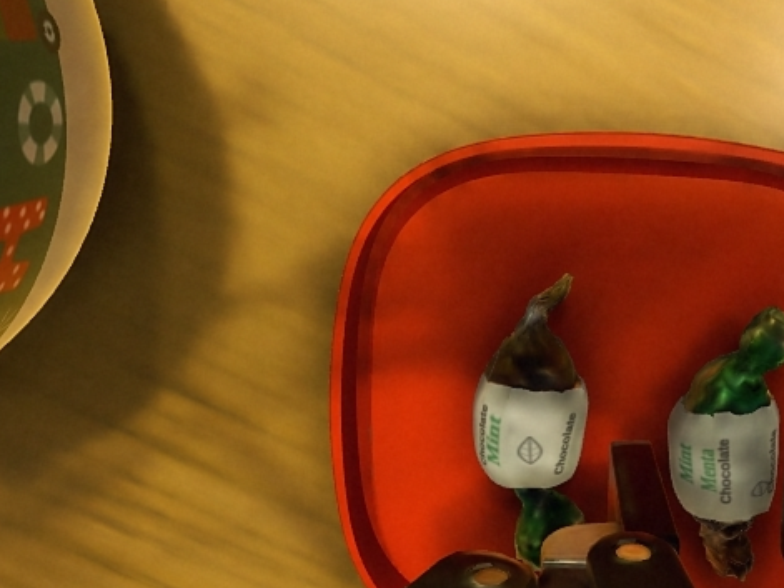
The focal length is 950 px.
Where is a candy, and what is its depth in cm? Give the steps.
Position in the image: (728, 435)
Edges: (667, 428), (778, 447)
Size in pixels = √((778 − 667)² + (447 − 428)²) = 113 px
Physical size ≈ 2.1 cm
Depth = focal length × physical size ÷ size in pixels = 950 × 2.1 ÷ 113 = 17.7 cm
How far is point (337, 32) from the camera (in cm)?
18.3
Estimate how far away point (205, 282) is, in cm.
19.7
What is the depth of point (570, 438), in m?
0.181
